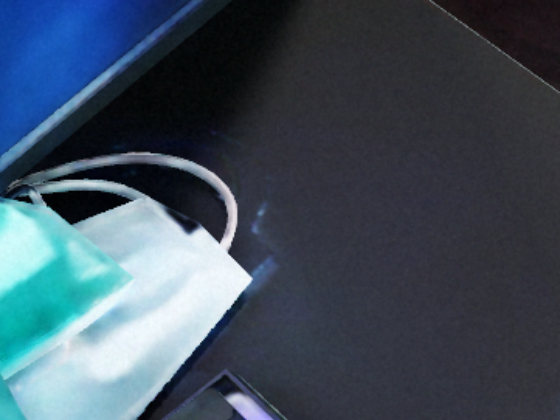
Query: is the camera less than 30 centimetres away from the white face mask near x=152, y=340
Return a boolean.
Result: false
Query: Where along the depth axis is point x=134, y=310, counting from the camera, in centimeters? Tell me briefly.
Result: Maybe 62.7 centimetres.
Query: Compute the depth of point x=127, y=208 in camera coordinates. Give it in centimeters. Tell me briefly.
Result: Looks like 65.6 centimetres.
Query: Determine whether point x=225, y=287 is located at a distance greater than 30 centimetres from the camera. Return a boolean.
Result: true
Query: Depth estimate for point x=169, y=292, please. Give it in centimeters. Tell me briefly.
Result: About 63.1 centimetres from the camera.
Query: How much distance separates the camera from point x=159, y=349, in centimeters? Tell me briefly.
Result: Somewhere near 62.3 centimetres.
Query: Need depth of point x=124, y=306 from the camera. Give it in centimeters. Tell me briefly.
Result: 62.8 centimetres, roughly.
